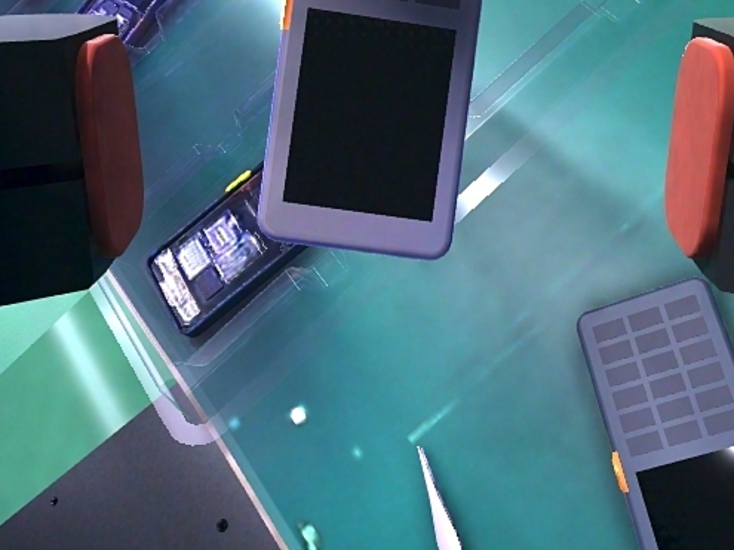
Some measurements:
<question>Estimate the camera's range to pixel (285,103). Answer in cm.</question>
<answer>23.5</answer>
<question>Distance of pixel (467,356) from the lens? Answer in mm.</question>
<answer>365</answer>
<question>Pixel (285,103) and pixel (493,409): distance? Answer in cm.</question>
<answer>17.0</answer>
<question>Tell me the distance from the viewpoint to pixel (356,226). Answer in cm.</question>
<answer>23.4</answer>
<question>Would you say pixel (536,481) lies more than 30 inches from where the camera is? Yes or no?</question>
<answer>No.</answer>
